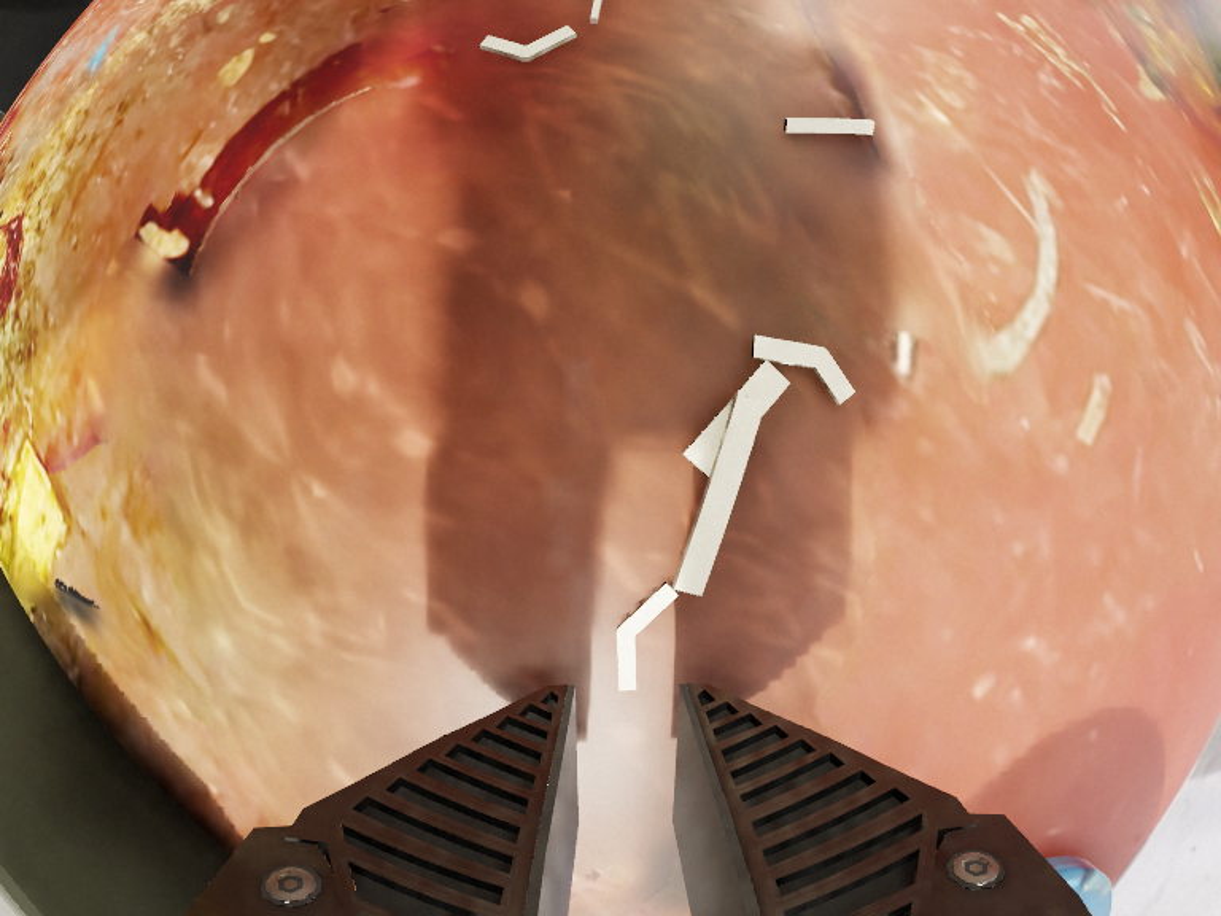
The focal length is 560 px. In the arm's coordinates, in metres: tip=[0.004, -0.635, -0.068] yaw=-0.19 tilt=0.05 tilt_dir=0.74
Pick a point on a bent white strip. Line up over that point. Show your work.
Bent white strip: at (635, 621)
Where the gripper would land: (621, 715)
Offset right in the picture ~ 0.001 m
Offset up in the picture ~ 0.020 m
Picture right, in the arm's axes = (cos(yaw), sin(yaw)) = (cos(-0.19), sin(-0.19)) = (0.982, -0.189)
Picture up, in the arm's axes = (-sin(yaw), cos(yaw)) = (0.189, 0.982)
Move = offset right * picture right + offset up * picture up = 0.001 * (0.982, -0.189) + 0.020 * (0.189, 0.982) = (0.005, 0.019) m
New position = tip + move = (0.004, -0.635) + (0.005, 0.019) = (0.009, -0.616) m
Length of the move = sqrt(0.005**2 + 0.019**2) = 0.01965 m
Lined up to begin with (within 0.02 m)? 0.01965 < 0.02, so yes
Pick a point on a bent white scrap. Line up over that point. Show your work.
Bent white scrap: at (562, 38)
Where the gripper would land: (621, 715)
Offset right in the picture ~ -0.013 m
Offset up in the picture ~ 0.137 m
Picture right, in the arm's axes = (cos(yaw), sin(yaw)) = (cos(-0.19), sin(-0.19)) = (0.982, -0.189)
Picture up, in the arm's axes = (-sin(yaw), cos(yaw)) = (0.189, 0.982)
Move = offset right * picture right + offset up * picture up = -0.013 * (0.982, -0.189) + 0.137 * (0.189, 0.982) = (0.013, 0.137) m
New position = tip + move = (0.004, -0.635) + (0.013, 0.137) = (0.017, -0.498) m
Length of the move = sqrt(0.013**2 + 0.137**2) = 0.138 m
Lined up to begin with (within 0.02 m)? 0.138 >= 0.02, so no
